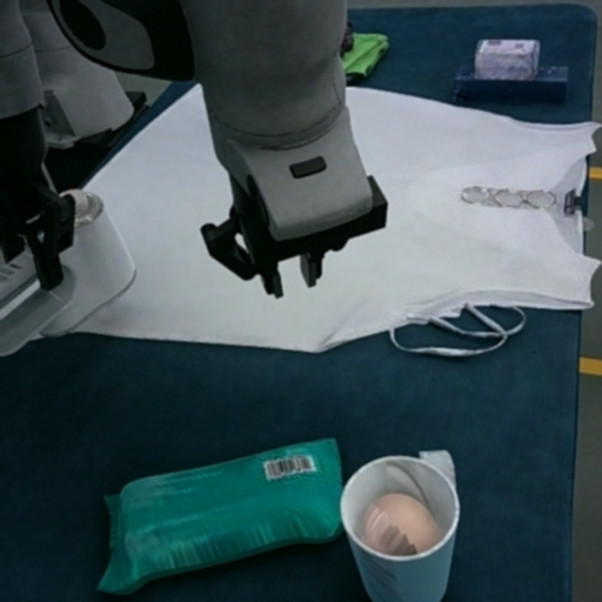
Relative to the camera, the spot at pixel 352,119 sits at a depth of 1065 mm.
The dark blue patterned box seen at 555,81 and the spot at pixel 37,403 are 801 mm apart.
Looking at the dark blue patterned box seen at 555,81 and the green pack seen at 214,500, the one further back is the dark blue patterned box.
